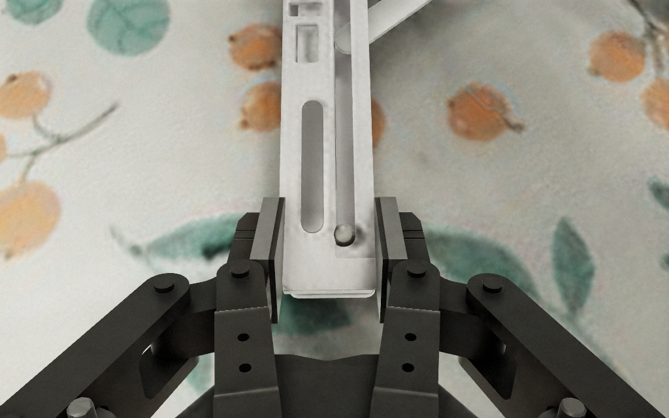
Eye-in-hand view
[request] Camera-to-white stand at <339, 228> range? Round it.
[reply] 20 cm
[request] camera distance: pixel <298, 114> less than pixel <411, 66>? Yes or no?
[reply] yes
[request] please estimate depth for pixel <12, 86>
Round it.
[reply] 24 cm
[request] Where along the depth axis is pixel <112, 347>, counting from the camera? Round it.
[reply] 14 cm
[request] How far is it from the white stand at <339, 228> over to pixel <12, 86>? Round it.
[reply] 14 cm
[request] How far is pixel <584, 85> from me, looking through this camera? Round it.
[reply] 24 cm
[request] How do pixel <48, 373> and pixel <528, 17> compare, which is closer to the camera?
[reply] pixel <48, 373>
